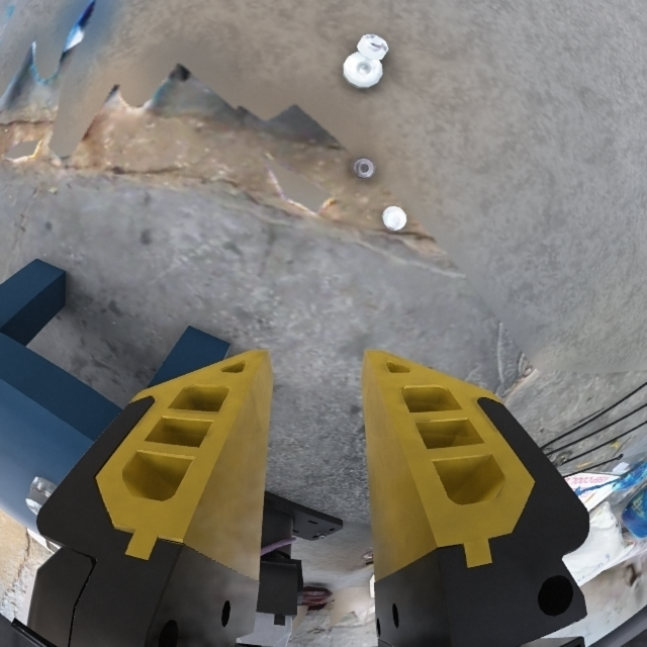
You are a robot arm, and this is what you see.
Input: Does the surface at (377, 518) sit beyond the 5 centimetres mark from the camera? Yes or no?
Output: yes
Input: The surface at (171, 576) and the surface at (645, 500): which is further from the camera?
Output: the surface at (645, 500)
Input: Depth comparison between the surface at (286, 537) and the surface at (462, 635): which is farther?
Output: the surface at (286, 537)
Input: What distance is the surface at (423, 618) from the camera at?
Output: 3.3 centimetres
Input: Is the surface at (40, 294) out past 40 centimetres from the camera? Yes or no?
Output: no
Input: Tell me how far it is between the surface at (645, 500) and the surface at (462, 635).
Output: 91.4 centimetres
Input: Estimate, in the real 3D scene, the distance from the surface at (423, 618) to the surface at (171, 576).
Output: 3.5 centimetres
